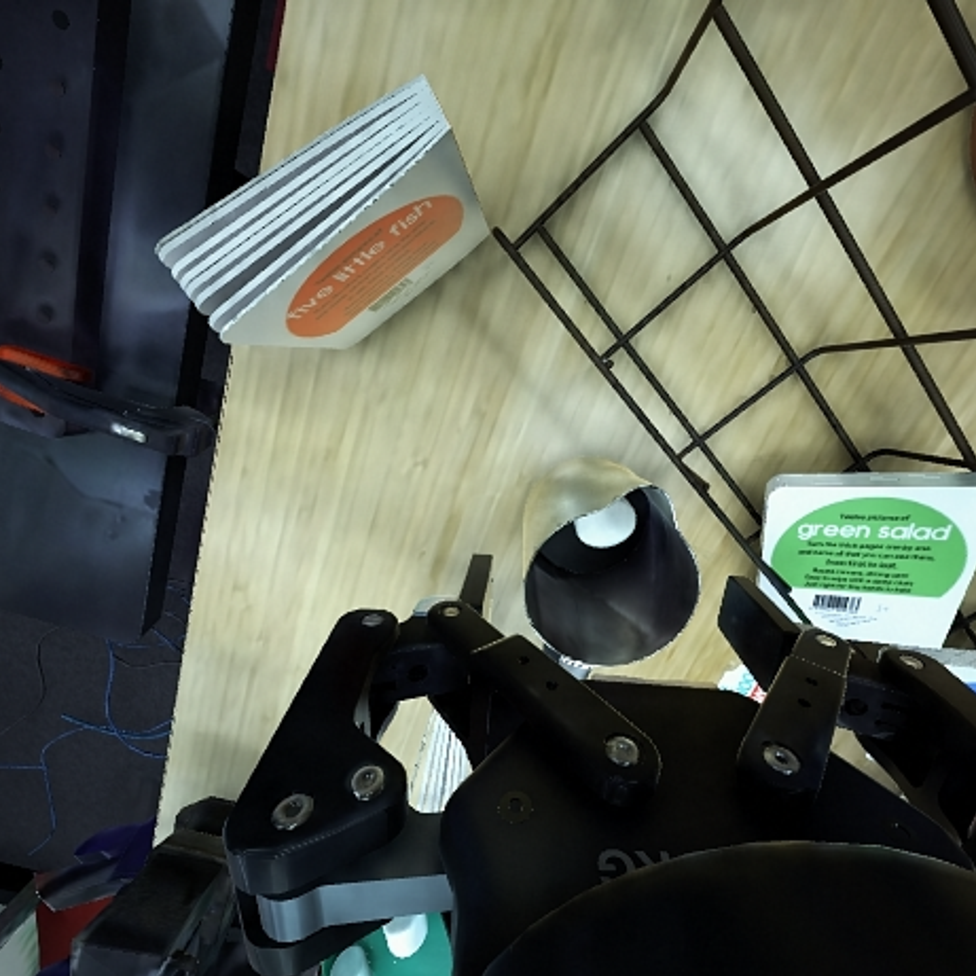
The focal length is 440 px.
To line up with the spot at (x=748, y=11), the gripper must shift right.
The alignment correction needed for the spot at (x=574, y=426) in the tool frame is 0.6 centimeters left and 4.4 centimeters up.
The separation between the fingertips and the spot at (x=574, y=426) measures 9.3 centimeters.
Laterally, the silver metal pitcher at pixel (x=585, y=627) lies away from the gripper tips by 0.3 centimeters left.
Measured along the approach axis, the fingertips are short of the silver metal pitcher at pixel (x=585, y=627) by 2.2 centimeters.
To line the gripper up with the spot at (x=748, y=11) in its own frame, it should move 6.1 centimeters right and 21.4 centimeters up.
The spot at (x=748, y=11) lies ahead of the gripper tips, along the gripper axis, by 8.2 centimeters.
